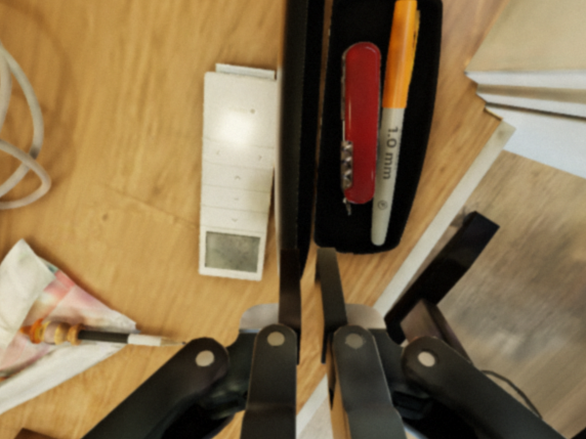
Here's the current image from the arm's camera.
Prompt: Let me know whether the red pocketknife at pixel (361, 105) is farther from the camera than 5 in. (yes/no)
Response: Yes

Prompt: Taking depth into account, what's the distance between the red pocketknife at pixel (361, 105) and the grey marker at pixel (385, 188)?
Response: The red pocketknife at pixel (361, 105) and the grey marker at pixel (385, 188) sit about 2.1 in from each other.

Prompt: Please verify whether the lens is less than 4 in from the white remote control at pixel (222, 209). (yes/no)
Response: No

Prompt: Measure the white remote control at pixel (222, 209) to the spot at pixel (271, 60), straight line.
Response: The 3D distance between the white remote control at pixel (222, 209) and the spot at pixel (271, 60) comes to 3.7 in.

